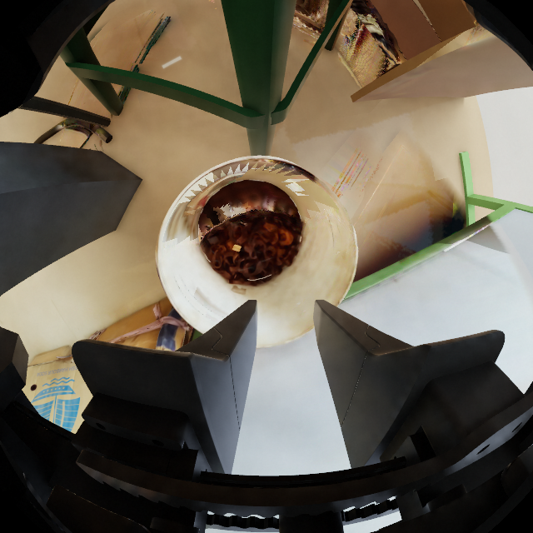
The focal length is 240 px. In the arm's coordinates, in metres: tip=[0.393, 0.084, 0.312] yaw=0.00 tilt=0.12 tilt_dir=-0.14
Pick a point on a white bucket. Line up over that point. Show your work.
White bucket: pixel (198, 306)
Spot straight below the gripper: (251, 212)
Offset right in the image ≈ -0.086 m
Offset up in the image ≈ -0.116 m
Image right, in the arm's axes = (cos(yaw), sin(yaw)) = (cos(0.00), sin(0.00)) = (1.000, 0.000)
Image up, in the arm's axes = (-sin(yaw), cos(yaw)) = (0.000, 1.000)
Move = offset right · image right + offset up · image up = -0.086 · (1.000, 0.000) + (-0.116) · (0.000, 1.000) = (-0.086, -0.116) m
Goal = tip + move = (0.393, 0.084) + (-0.086, -0.116) = (0.307, -0.032) m
Distance to move = √((-0.086)² + (-0.116)²) = 0.144 m
Already lined up (within 0.02 m)? 0.144 ≥ 0.02, so no
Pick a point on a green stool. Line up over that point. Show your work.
Green stool: pixel (262, 37)
Spot straight below the gripper: (251, 212)
Offset right in the image ≈ -0.005 m, ignoring height (the point only appears right of the landing spot because of the viewpoint)
Offset up in the image ≈ 0.166 m
Image right, in the arm's axes = (cos(yaw), sin(yaw)) = (cos(0.00), sin(0.00)) = (1.000, 0.000)
Image up, in the arm's axes = (-sin(yaw), cos(yaw)) = (0.000, 1.000)
Move = offset right · image right + offset up · image up = -0.005 · (1.000, 0.000) + 0.166 · (0.000, 1.000) = (-0.005, 0.166) m
Goal = tip + move = (0.393, 0.084) + (-0.005, 0.166) = (0.388, 0.250) m
Distance to move = √((-0.005)² + 0.166²) = 0.166 m
Already lined up (within 0.02 m)? 0.166 ≥ 0.02, so no
